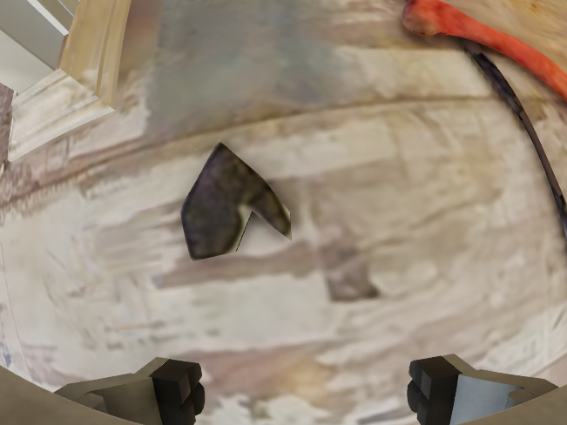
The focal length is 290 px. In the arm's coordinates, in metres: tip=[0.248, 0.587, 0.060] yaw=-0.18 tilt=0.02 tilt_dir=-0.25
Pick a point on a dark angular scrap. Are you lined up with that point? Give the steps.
Dark angular scrap: at (226, 220)
Where the gripper would land: (303, 342)
Error right in the image: about -0.032 m
Error up in the image: about 0.055 m
Image right, in the arm's axes = (cos(yaw), sin(yaw)) = (cos(-0.18), sin(-0.18)) = (0.984, -0.179)
Image up, in the arm's axes = (-sin(yaw), cos(yaw)) = (0.179, 0.984)
Move = error right * image right + error up * image up = -0.032 * (0.984, -0.179) + 0.055 * (0.179, 0.984) = (-0.022, 0.060) m
Target = tip + move = (0.248, 0.587) + (-0.022, 0.060) = (0.226, 0.647) m
Distance to move = sqrt((-0.022)^2 + 0.060^2) = 0.064 m
Lined up (within 0.02 m)? 0.064 >= 0.02, so no
